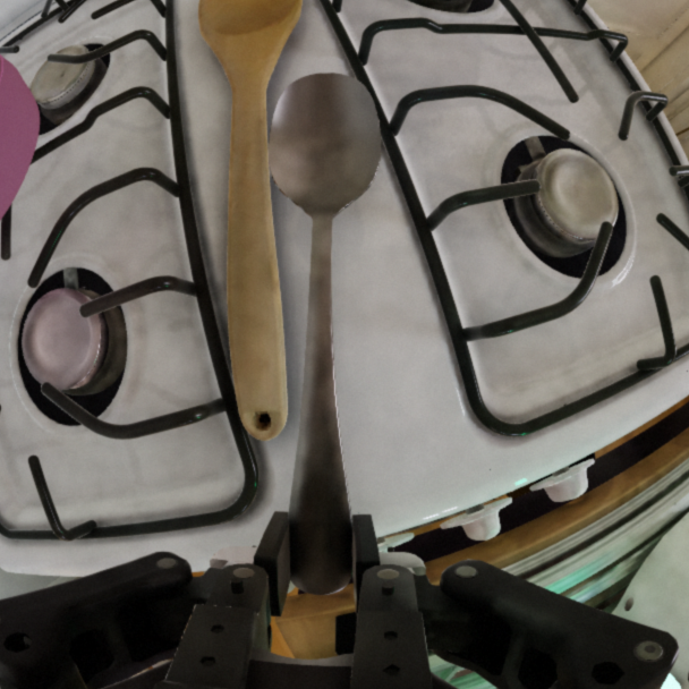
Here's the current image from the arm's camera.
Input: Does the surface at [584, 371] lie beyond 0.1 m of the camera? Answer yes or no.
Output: yes
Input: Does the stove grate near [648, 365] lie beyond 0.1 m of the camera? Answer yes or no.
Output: yes
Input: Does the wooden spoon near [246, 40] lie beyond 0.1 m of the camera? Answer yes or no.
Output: yes
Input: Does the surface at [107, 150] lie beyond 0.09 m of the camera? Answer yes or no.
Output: yes
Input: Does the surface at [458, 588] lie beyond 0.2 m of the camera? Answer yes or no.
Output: no
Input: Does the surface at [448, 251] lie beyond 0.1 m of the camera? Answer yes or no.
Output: yes
